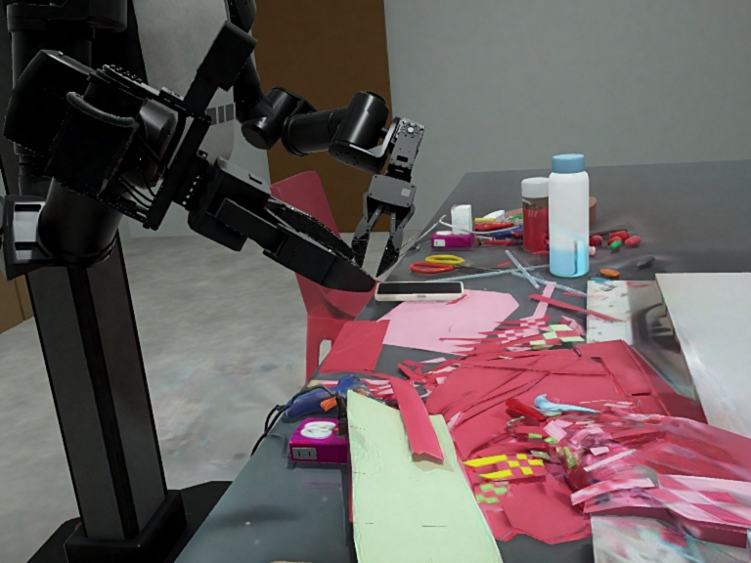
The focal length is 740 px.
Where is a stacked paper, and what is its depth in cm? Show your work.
Pixel: (565, 365)
Opposite edges: (536, 361), (606, 366)
Size in pixels = sqrt((606 - 536)^2 + (366 - 361)^2) = 70 px
True size: about 9.5 cm
Depth = focal length * true size / size in pixels = 740 * 9.5 / 70 = 100.4 cm
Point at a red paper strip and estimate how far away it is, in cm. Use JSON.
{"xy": [417, 414], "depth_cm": 91.7}
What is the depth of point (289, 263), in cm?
57.2
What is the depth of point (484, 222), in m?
1.77
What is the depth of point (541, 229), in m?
1.66
